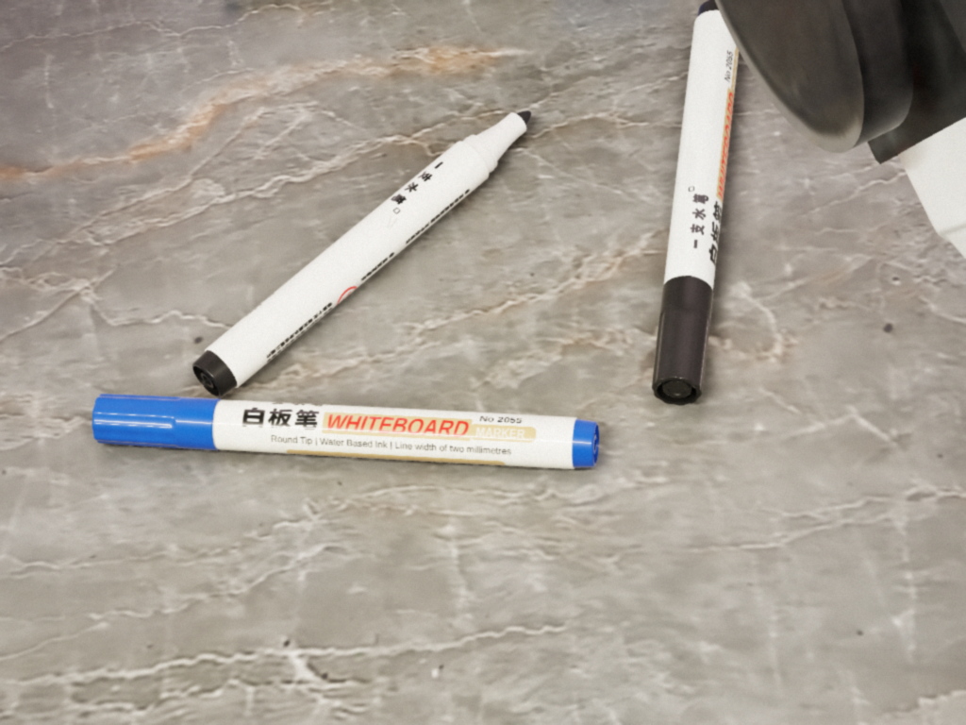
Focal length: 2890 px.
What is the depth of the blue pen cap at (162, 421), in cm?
81.9
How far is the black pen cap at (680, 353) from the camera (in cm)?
80.7
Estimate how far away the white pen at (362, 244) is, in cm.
80.9
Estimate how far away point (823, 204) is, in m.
0.818
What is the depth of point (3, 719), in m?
0.749
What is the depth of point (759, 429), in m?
0.776
